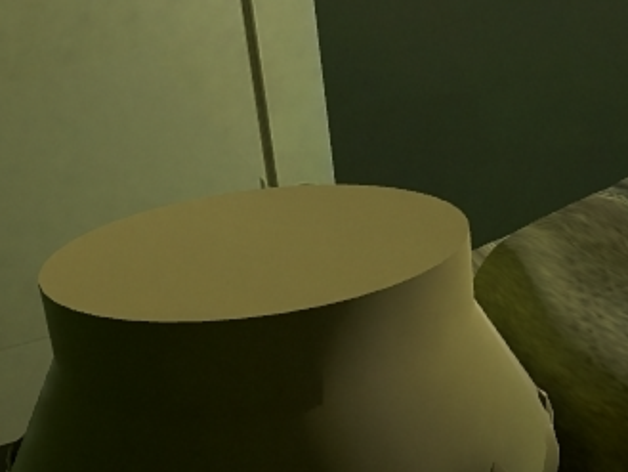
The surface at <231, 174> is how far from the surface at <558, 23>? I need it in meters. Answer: Approximately 0.82 m.
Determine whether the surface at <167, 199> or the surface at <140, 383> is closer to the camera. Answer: The surface at <140, 383>.
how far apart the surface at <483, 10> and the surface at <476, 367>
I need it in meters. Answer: Approximately 1.84 m.
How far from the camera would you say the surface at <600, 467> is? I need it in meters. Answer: Approximately 0.26 m.
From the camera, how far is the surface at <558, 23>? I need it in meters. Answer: Approximately 2.07 m.
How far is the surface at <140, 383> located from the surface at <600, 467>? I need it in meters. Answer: Approximately 0.13 m.
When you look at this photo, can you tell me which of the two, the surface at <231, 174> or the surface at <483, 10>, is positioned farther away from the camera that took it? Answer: The surface at <483, 10>.
